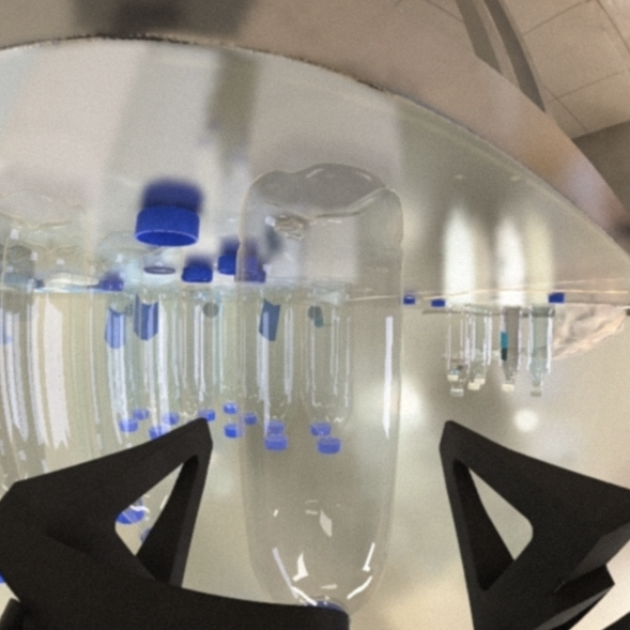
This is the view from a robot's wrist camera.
[request] What depth would a depth sensor at the camera report for the clear water bottle located at (312, 365) in inches? Tell me briefly.
[reply] It's about 3.1 in away.
[request] Would you say the spot at (488, 546) or the loose blue cap located at (186, 230) is farther from the camera? Tell me briefly.
[reply] The more distant is the loose blue cap located at (186, 230).
[request] I want to know how far the spot at (581, 509) is from the camera. (in inches) Tell me briefly.
[reply] The spot at (581, 509) sits about 1.4 in away.
